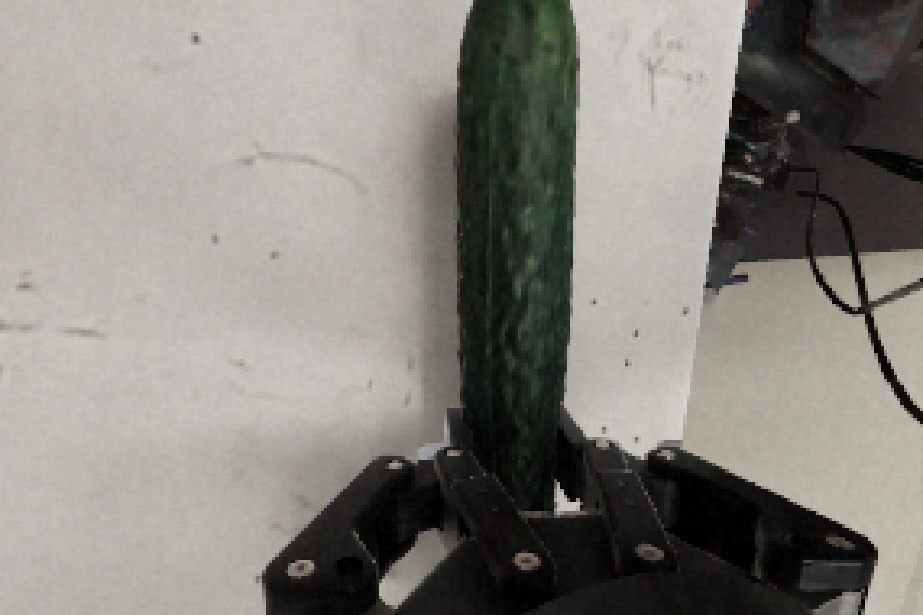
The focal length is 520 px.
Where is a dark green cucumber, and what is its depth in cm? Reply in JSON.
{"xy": [529, 46], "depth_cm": 14.5}
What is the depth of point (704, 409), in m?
0.883
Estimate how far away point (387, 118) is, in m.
0.218
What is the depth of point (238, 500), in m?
0.261
